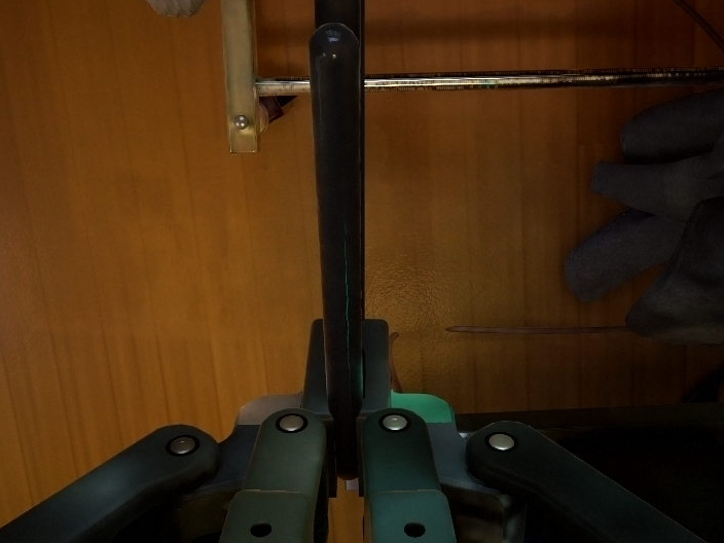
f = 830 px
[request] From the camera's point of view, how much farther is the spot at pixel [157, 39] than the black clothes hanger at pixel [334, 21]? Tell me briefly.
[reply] 70.4 centimetres behind.
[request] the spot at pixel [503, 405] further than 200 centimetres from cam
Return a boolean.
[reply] False
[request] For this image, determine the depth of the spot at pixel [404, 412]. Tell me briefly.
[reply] 14.8 centimetres, roughly.
